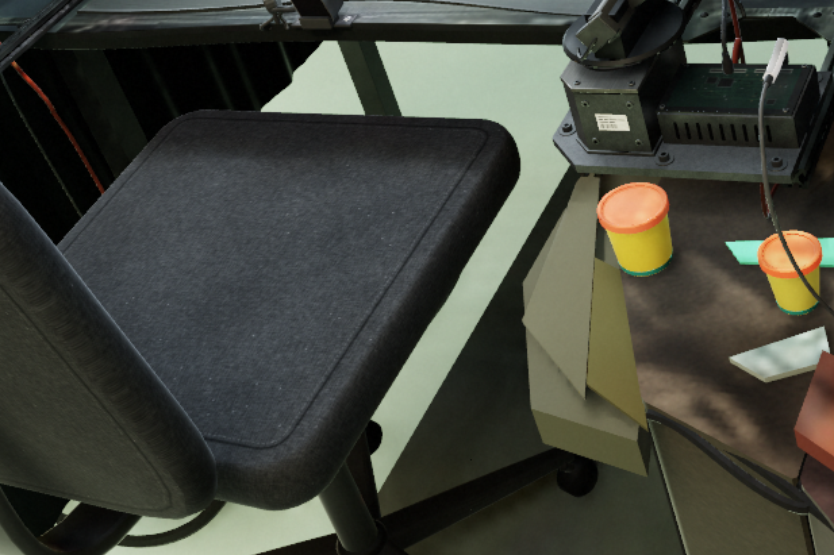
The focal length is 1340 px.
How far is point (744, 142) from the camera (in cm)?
106.4
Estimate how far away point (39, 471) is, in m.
1.200
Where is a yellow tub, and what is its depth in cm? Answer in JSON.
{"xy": [623, 205], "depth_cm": 124.9}
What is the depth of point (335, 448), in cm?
120.1
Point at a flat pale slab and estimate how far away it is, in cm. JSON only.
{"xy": [754, 361], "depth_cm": 112.3}
